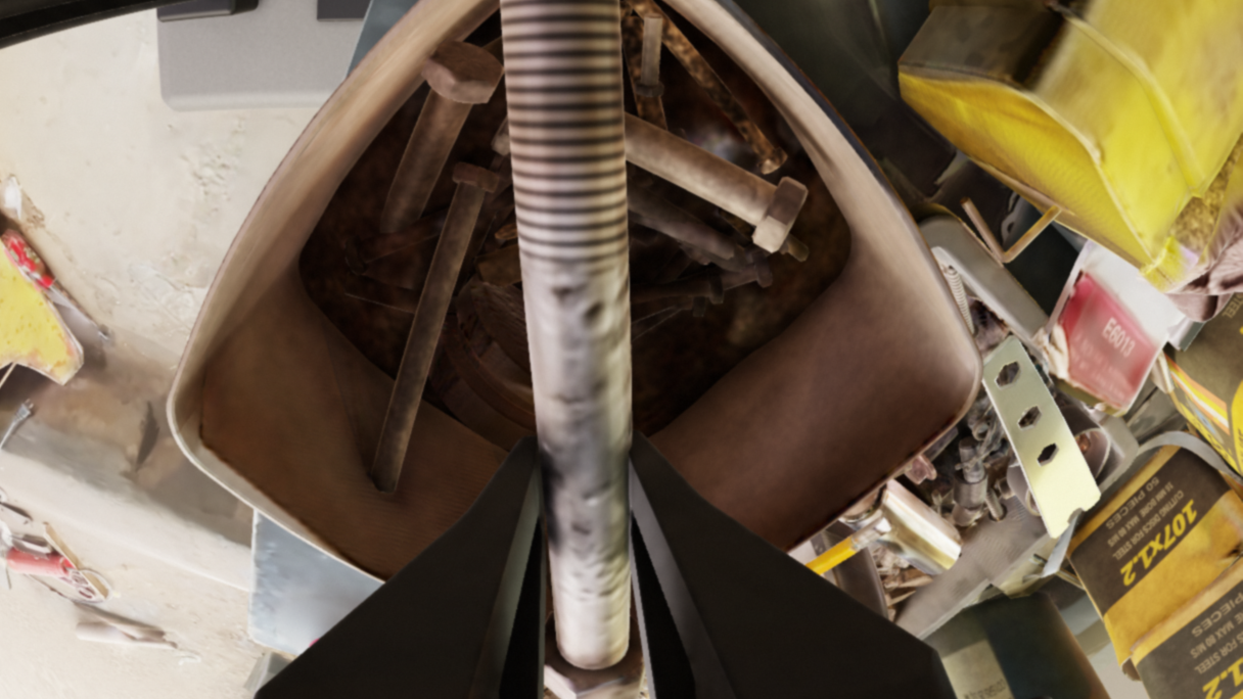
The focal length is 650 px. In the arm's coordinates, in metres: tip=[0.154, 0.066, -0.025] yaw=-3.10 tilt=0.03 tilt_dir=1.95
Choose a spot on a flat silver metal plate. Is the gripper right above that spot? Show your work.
Flat silver metal plate: at (1073, 477)
Spot straight below the gripper: (568, 277)
Error right in the picture ≈ 0.232 m
Error up in the picture ≈ -0.107 m
Picture right, in the arm's axes = (cos(yaw), sin(yaw)) = (cos(-3.10), sin(-3.10)) = (-0.999, -0.042)
Picture up, in the arm's axes = (-sin(yaw), cos(yaw)) = (0.042, -0.999)
Move = error right * picture right + error up * picture up = 0.232 * (-0.999, -0.042) + (-0.107) * (0.042, -0.999) = (-0.236, 0.097) m
Goal = tip + move = (0.154, 0.066) + (-0.236, 0.097) = (-0.082, 0.163) m
Distance to move = sqrt((-0.236)^2 + 0.097^2) = 0.255 m
Lined up (within 0.02 m)? 0.255 >= 0.02, so no
